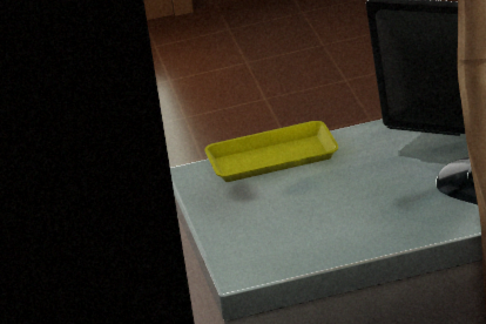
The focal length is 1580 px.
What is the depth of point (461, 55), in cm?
267.3
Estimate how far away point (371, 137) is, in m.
3.16
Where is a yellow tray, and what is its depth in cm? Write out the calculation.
Position in the image: (241, 153)
Opposite edges: (211, 164), (333, 137)
Span in pixels = √((333 − 211)² + (164 − 137)²) = 125 px
Physical span ≈ 24.9 cm
Depth = focal length × physical span ÷ span in pixels = 1580 × 24.9 ÷ 125 = 314.7 cm
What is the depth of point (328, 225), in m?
2.90
